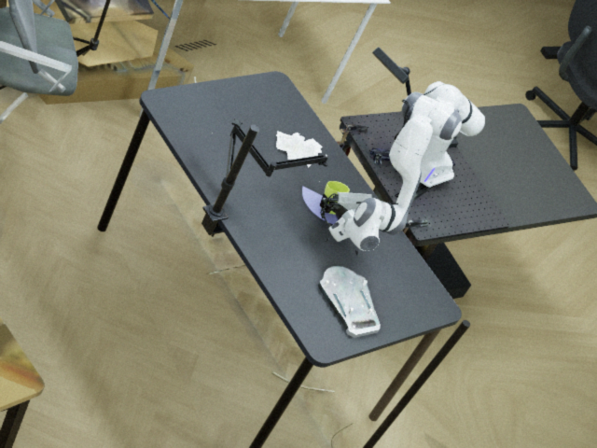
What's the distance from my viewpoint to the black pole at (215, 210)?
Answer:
Estimated at 4.53 m.
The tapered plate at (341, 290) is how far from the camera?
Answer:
4.50 m, roughly.
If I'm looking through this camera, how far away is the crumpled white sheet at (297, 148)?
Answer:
The crumpled white sheet at (297, 148) sits about 4.90 m away.
